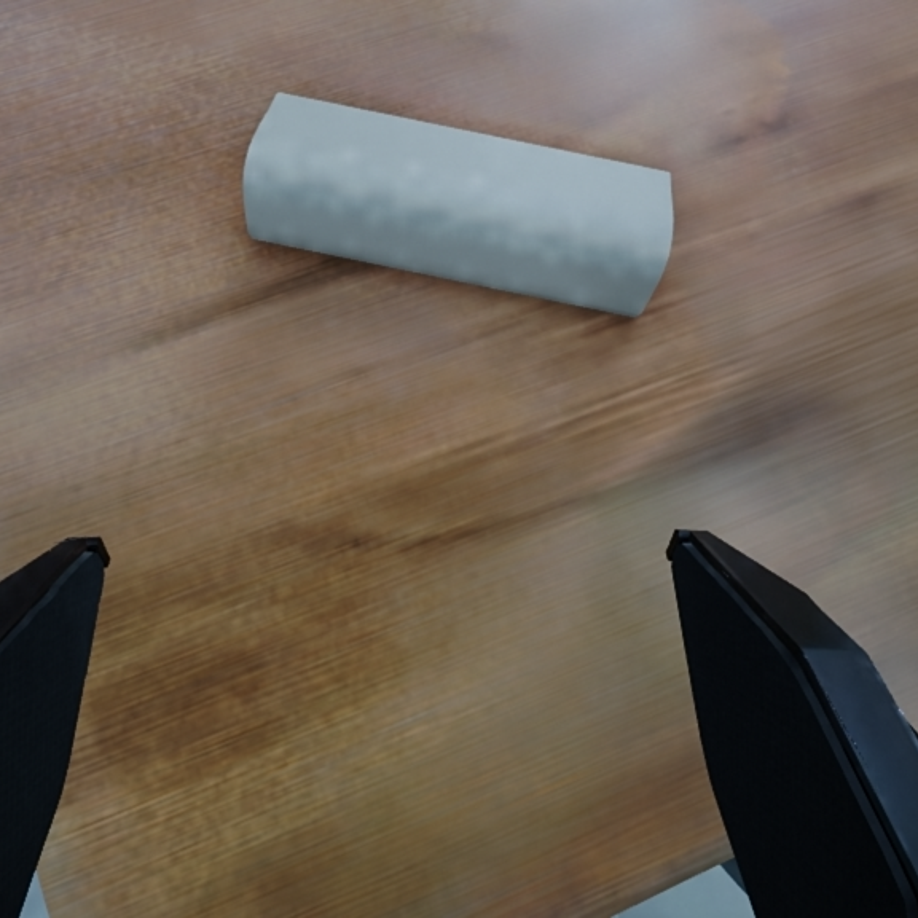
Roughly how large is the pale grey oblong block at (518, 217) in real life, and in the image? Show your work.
True span ≈ 16.6 cm
Edge pixels: (245, 161), (670, 248)
Span in the image = √((670 − 245)² + (248 − 161)²) = 434 px
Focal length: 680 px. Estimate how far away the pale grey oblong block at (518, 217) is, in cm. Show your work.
Distance = focal length × true span / span in the image = 680 × 16.6 / 434 = 26.0 cm
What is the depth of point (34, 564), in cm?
9.0
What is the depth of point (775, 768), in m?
0.07
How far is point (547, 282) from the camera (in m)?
0.28
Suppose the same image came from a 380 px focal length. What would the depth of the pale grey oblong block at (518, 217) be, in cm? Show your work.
Distance = focal length × true span / span in the image = 380 × 16.6 / 434 = 14.5 cm
